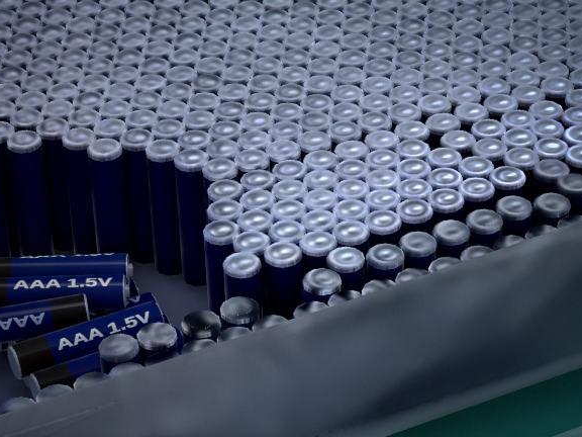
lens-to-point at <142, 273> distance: 65.7 cm
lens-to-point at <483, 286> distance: 58.0 cm
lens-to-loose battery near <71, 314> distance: 61.1 cm
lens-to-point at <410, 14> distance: 69.2 cm
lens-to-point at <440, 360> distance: 57.8 cm
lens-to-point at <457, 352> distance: 57.9 cm
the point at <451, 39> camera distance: 67.8 cm
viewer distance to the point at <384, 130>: 63.6 cm
